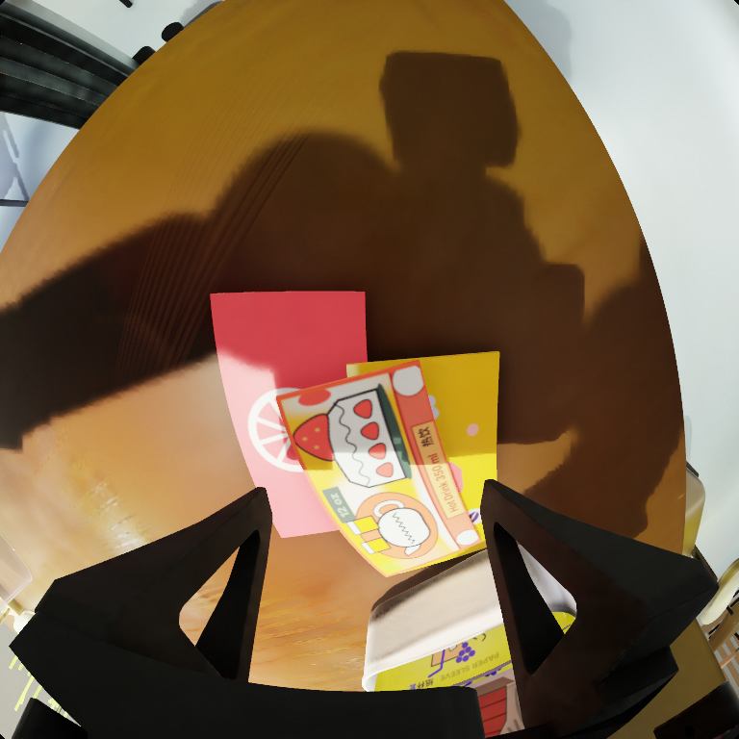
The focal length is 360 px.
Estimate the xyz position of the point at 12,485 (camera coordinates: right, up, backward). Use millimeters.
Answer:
(-281, -91, -170)

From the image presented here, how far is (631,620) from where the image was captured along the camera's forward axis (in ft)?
0.111

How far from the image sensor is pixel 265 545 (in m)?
0.101

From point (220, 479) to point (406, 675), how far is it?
0.149m

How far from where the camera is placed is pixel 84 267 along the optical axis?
12.0cm

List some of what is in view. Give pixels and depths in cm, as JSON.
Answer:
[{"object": "white dish", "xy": [410, 620], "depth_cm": 15.5}, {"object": "orange printed paper", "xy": [414, 496], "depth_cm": 14.8}]

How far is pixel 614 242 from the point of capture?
117 mm

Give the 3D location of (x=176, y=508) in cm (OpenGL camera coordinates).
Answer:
(-10.4, -7.5, -16.4)

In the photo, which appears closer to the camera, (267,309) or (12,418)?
(267,309)

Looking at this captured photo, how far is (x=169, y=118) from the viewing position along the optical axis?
0.330ft

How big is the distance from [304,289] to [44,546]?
0.327 m

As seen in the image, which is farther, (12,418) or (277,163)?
(12,418)

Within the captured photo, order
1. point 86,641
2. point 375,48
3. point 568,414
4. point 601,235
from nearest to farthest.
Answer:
1. point 86,641
2. point 375,48
3. point 601,235
4. point 568,414

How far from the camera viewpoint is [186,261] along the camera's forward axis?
12.1 centimetres

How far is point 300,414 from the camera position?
5.28 inches

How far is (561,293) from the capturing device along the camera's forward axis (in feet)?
0.410

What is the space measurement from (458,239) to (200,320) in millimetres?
103

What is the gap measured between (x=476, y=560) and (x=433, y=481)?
62mm
